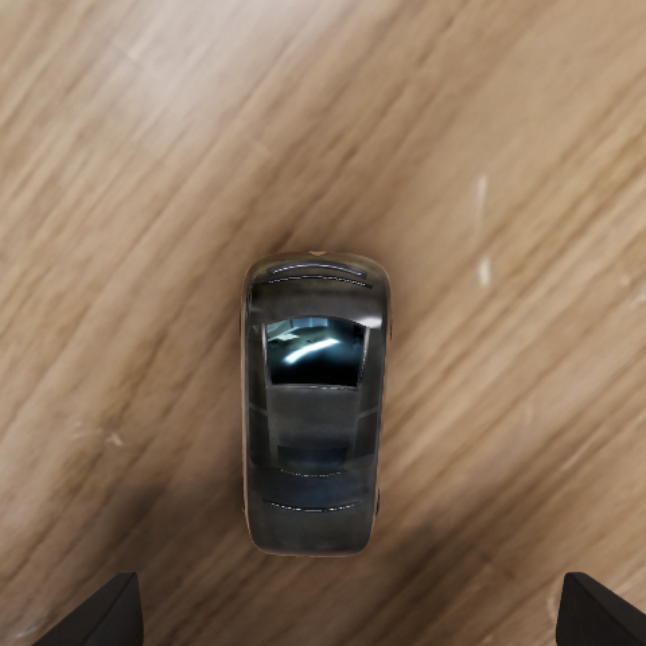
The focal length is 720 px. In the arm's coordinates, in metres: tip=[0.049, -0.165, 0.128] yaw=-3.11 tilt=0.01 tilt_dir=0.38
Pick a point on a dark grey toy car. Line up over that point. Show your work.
Dark grey toy car: pixel (339, 300)
Spot straight below the gripper: (344, 467)
Gap right in the image ≈ -0.002 m
Gap up in the image ≈ 0.036 m
Image right, in the arm's axes = (cos(yaw), sin(yaw)) = (cos(-3.11), sin(-3.11)) = (-1.000, -0.032)
Image up, in the arm's axes = (-sin(yaw), cos(yaw)) = (0.032, -1.000)
Move = gap right × image right + gap up × image up = -0.002 × (-1.000, -0.032) + 0.036 × (0.032, -1.000) = (0.003, -0.036) m
New position = tip + move = (0.049, -0.165) + (0.003, -0.036) = (0.052, -0.201) m
Length of the move = √(0.003² + (-0.036)²) = 0.036 m
Lined up before the move (within 0.02 m)? 0.036 ≥ 0.02, so no
